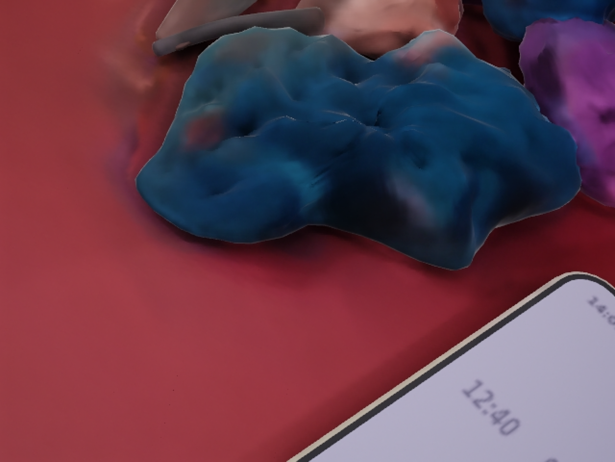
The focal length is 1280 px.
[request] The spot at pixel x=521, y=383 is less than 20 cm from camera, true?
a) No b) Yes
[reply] a) No
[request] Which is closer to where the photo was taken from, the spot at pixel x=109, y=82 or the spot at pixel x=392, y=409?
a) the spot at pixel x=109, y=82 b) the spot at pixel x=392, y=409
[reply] b) the spot at pixel x=392, y=409
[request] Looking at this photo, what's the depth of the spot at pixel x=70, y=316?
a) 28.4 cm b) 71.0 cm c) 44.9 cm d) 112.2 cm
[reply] a) 28.4 cm
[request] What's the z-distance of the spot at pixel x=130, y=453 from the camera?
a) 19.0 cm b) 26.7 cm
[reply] b) 26.7 cm
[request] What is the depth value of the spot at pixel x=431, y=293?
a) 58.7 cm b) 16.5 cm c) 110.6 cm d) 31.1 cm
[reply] d) 31.1 cm
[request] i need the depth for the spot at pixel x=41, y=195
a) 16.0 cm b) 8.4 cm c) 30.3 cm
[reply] c) 30.3 cm
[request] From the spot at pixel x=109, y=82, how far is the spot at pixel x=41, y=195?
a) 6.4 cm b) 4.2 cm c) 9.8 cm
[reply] b) 4.2 cm
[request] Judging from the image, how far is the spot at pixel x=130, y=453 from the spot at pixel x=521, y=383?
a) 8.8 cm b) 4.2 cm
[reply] a) 8.8 cm
